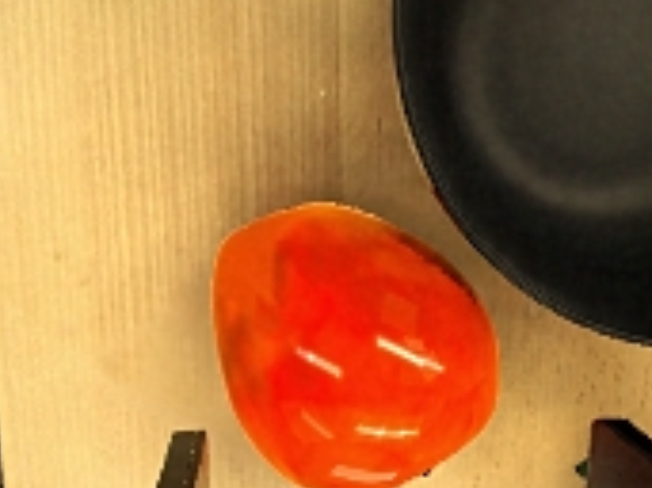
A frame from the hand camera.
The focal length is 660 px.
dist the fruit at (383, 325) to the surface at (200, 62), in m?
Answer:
Going straight from the fruit at (383, 325) to the surface at (200, 62) covers 0.114 metres.
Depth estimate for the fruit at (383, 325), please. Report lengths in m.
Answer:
Looking through the camera, the fruit at (383, 325) is about 0.160 metres away.
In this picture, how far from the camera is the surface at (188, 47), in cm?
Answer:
The distance from the camera to the surface at (188, 47) is 21.8 centimetres.
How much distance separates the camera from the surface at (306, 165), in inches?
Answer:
Seen from the camera, the surface at (306, 165) lies at a depth of 8.9 inches.
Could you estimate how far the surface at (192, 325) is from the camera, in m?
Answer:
Along the camera's viewing axis, the surface at (192, 325) is 0.226 metres out.
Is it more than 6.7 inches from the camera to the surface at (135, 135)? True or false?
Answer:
True.
